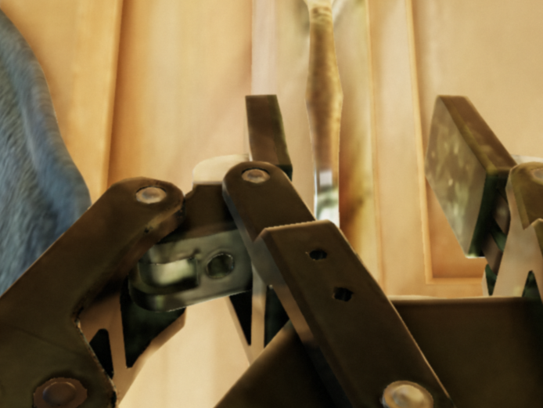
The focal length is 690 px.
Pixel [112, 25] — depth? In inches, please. 9.8 inches
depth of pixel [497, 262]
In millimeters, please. 134 millimeters
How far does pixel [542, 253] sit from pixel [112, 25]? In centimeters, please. 19.0 centimeters
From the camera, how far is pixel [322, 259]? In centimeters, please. 9.5 centimeters
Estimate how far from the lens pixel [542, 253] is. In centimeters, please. 10.0 centimeters
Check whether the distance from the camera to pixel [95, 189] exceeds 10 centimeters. yes
